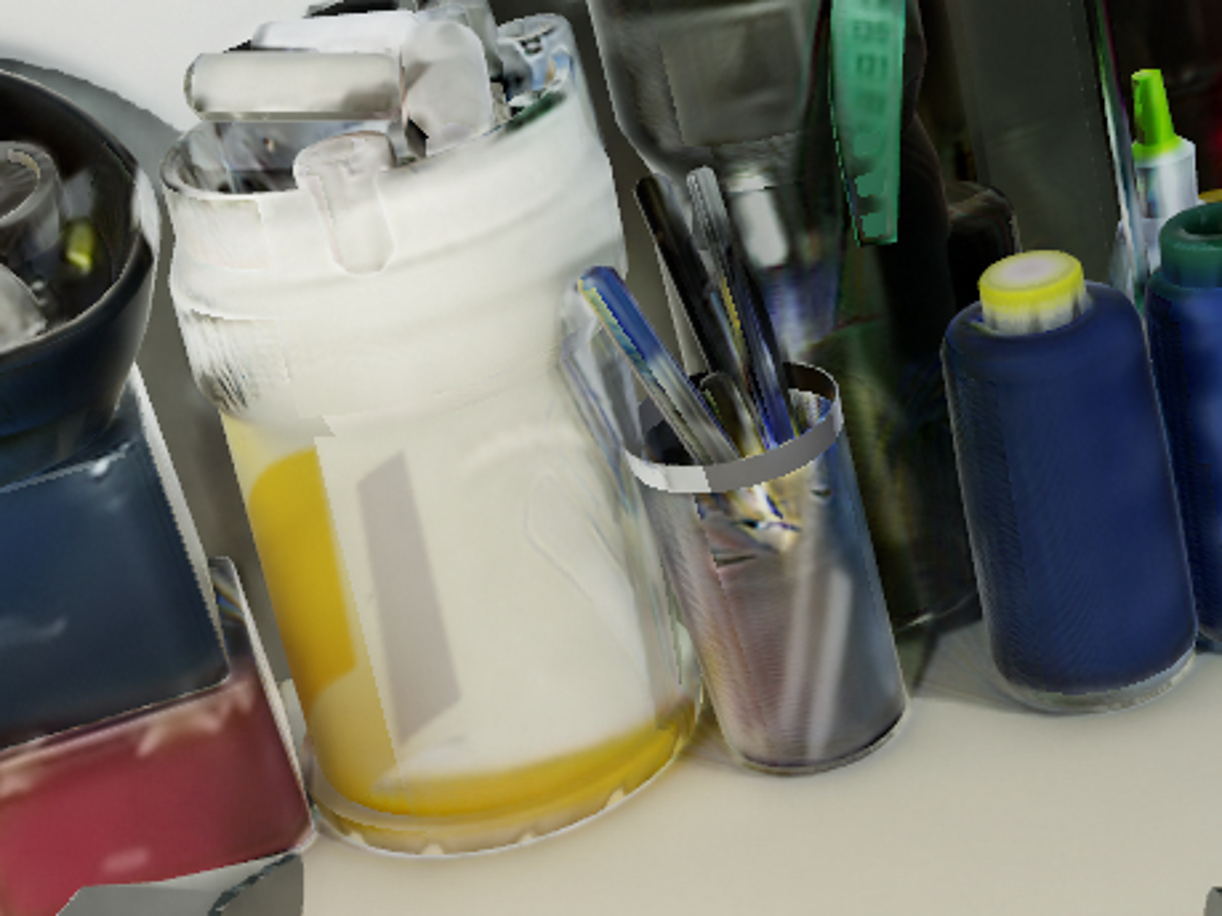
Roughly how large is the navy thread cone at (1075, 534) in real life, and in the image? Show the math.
Actual size: about 11.7 cm
Endpoints: (1027, 252), (1105, 705)
Apparent size = sqrt((1105 - 1027)^2 + (705 - 252)^2) = 460 px
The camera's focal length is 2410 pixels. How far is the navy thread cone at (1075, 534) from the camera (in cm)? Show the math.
Distance from the camera = focal length * actual size / apparent size = 2410 * 11.7 / 460 = 61.3 cm
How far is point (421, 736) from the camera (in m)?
0.615
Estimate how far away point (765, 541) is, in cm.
59.7
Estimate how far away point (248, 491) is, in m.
0.615
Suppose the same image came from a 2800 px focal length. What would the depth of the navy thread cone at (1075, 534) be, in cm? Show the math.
Distance from the camera = focal length * actual size / apparent size = 2800 * 11.7 / 460 = 71.2 cm
